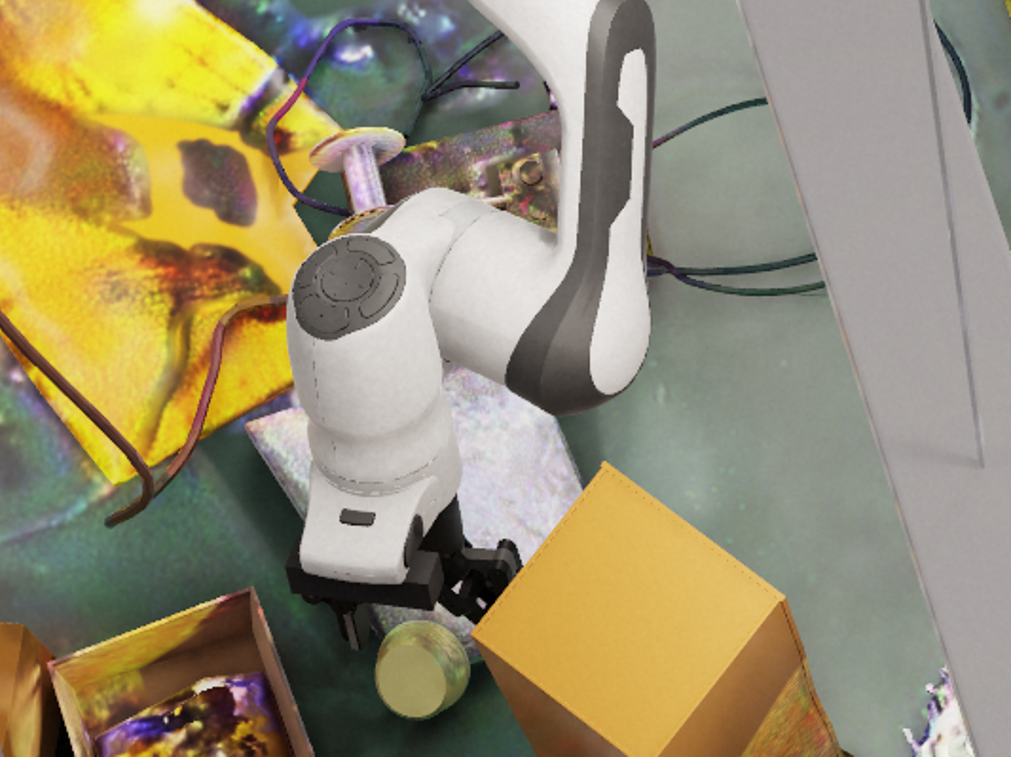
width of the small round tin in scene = 0.06 metres
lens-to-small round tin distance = 2.75 metres
